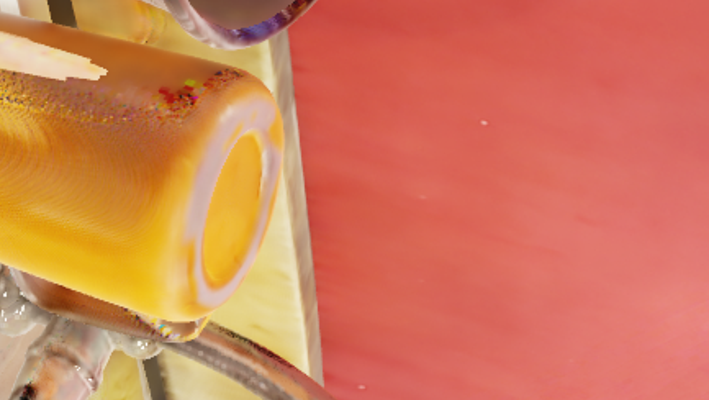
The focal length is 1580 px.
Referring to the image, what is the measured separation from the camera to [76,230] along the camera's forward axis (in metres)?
0.48

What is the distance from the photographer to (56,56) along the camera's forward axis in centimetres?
49.2

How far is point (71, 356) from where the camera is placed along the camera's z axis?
57.7 centimetres

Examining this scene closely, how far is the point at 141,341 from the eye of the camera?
58.8cm

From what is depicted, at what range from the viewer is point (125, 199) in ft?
1.55

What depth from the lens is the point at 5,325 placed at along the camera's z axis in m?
0.60
